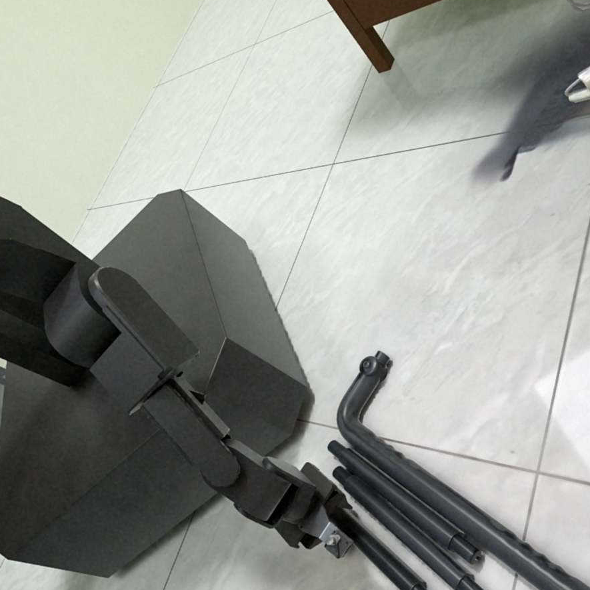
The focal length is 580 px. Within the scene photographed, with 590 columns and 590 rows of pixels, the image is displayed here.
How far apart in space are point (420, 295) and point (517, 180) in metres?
0.256

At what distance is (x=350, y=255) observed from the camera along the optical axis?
116.3cm

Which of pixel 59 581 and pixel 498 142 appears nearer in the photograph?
pixel 498 142

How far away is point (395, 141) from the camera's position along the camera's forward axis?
1.250 metres

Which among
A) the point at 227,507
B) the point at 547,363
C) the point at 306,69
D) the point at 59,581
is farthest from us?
the point at 306,69

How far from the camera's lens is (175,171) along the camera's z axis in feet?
6.192

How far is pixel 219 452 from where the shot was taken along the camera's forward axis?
0.717m

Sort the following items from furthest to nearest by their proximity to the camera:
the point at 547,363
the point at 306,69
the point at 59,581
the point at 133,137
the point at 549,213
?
1. the point at 133,137
2. the point at 306,69
3. the point at 59,581
4. the point at 549,213
5. the point at 547,363

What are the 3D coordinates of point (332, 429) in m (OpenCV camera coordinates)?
(0.064, 0.229, 0.977)

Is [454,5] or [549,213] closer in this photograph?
[549,213]

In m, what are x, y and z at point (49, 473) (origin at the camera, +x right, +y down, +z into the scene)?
(-0.436, 0.316, 1.021)

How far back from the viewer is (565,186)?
921 mm

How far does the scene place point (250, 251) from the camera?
54.85 inches

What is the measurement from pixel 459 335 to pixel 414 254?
20.5cm

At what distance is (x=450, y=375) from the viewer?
0.884 metres

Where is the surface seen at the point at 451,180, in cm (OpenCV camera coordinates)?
(29.4, -21.6, 108.8)

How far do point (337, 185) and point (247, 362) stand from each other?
0.549m

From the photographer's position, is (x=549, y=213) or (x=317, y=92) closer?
(x=549, y=213)

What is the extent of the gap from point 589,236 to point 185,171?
4.250 feet

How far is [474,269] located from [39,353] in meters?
0.784

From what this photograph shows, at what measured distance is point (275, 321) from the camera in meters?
1.134

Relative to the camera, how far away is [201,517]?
3.505 feet

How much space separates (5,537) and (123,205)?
1.252m
